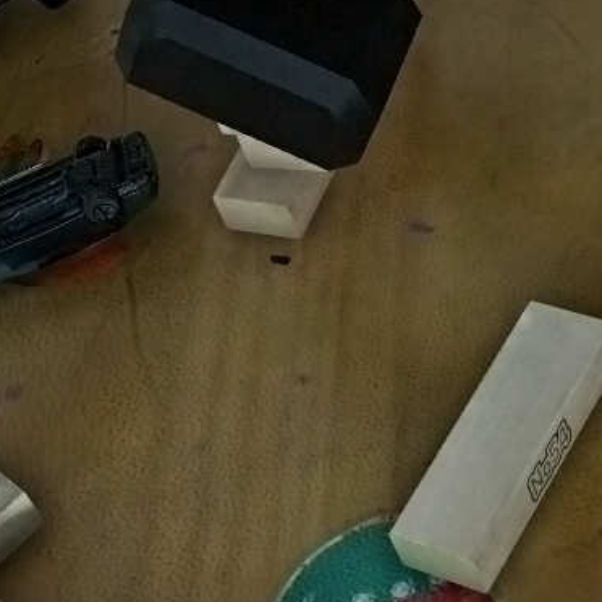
What's the depth of the black toy car seen at 8,228 in this frame? Answer in cm. Format: JSON
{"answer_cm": 64.3}
The spot at 518,572 — depth? Answer in cm. Format: JSON
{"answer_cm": 54.0}
What's the 3D distance the wooden block seen at 575,355 to the black toy car seen at 8,228? Answer in cm. Format: JSON
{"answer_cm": 17.7}
Find which of the wooden block seen at 575,355 and the spot at 190,193 lies farther from the camera. Format: JSON
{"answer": "spot at 190,193"}
Quick one: the spot at 280,196 or the spot at 358,20, which is farther out from the camera? Format: JSON
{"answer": "spot at 280,196"}
So how far away from us is the spot at 390,518 in this picture? Answer in cm. Format: JSON
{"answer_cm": 56.2}
Find the distance between the spot at 356,337 and the camera. Answer in cm. Format: JSON
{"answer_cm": 60.3}
